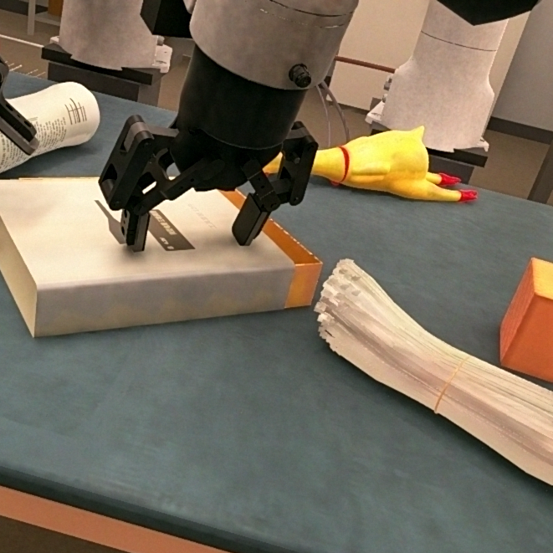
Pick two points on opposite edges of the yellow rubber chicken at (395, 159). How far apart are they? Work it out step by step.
Physical size ≈ 7.2 cm
Opposite edges: (393, 194), (398, 131)
Apparent size = √((398 - 393)² + (194 - 131)²) = 63 px
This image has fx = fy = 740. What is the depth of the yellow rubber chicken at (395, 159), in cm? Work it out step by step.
Depth = focal length × physical size / apparent size = 740 × 7.2 / 63 = 84.6 cm
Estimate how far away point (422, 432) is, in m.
0.49
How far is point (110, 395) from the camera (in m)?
0.46
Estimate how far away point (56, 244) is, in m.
0.52
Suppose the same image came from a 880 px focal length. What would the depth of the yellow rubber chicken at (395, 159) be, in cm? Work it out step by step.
Depth = focal length × physical size / apparent size = 880 × 7.2 / 63 = 100.6 cm
